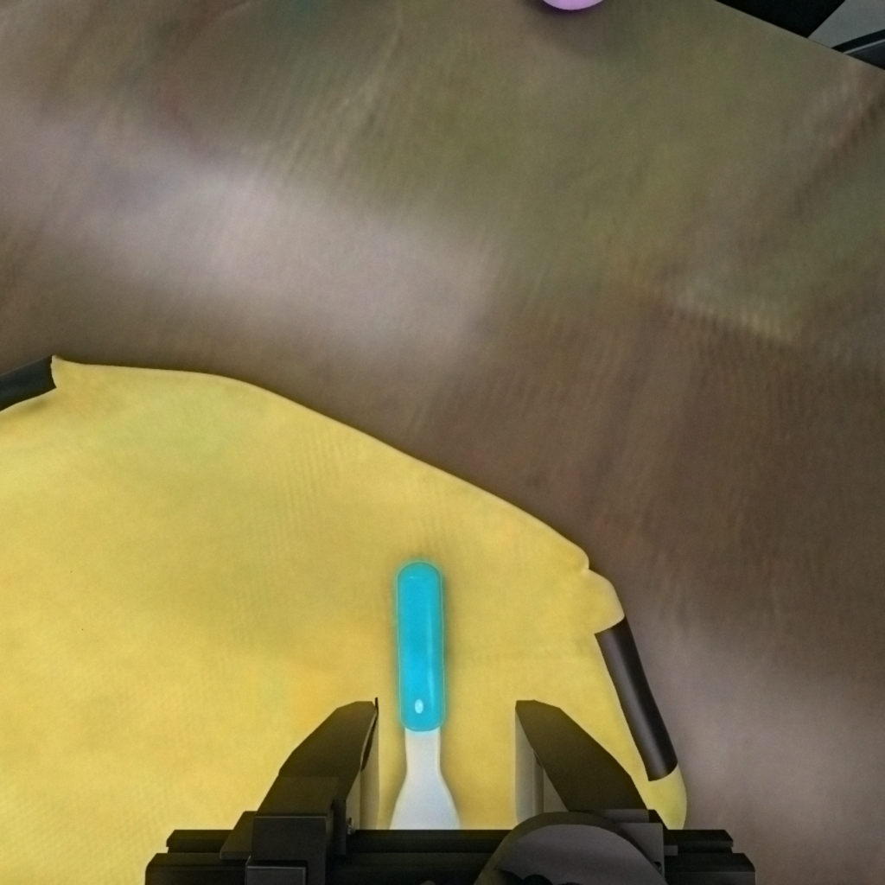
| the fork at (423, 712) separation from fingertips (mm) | 30 |
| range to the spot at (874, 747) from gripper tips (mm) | 152 |
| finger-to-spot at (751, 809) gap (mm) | 117 |
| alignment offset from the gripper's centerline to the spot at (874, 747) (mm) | right by 142, down by 22 |
